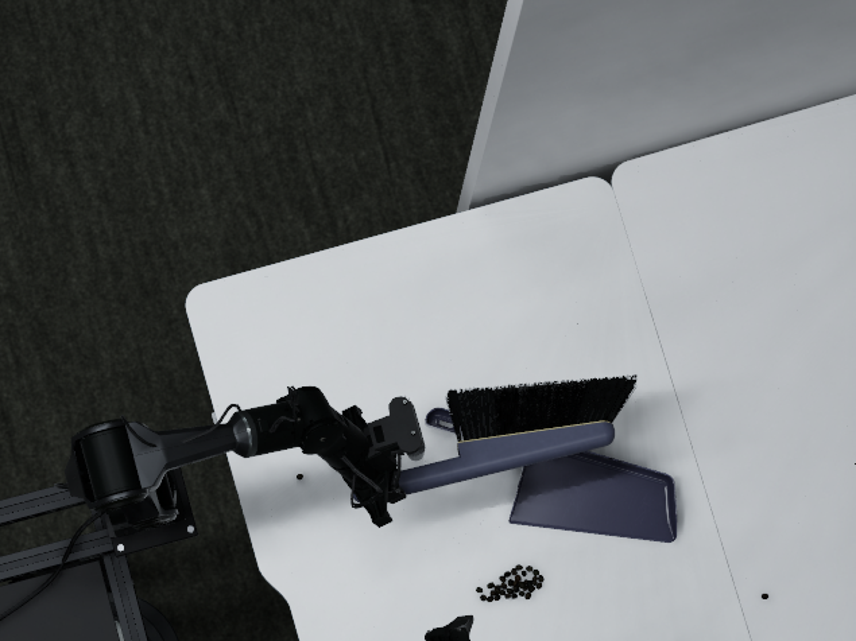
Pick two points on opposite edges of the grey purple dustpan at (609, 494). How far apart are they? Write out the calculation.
Real size ≈ 20.9 cm
Edges: (519, 483), (676, 503)
Size in the image = √((676 − 519)² + (503 − 483)²) = 158 px
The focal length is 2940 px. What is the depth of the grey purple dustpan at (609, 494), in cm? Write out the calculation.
Distance = focal length × real size ÷ size in the image = 2940 × 20.9 ÷ 158 = 388.9 cm
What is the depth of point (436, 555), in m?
3.893
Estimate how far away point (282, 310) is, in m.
3.942
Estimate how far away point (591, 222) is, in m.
3.966
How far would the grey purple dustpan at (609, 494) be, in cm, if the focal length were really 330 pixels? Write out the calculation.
Distance = focal length × real size ÷ size in the image = 330 × 20.9 ÷ 158 = 43.7 cm
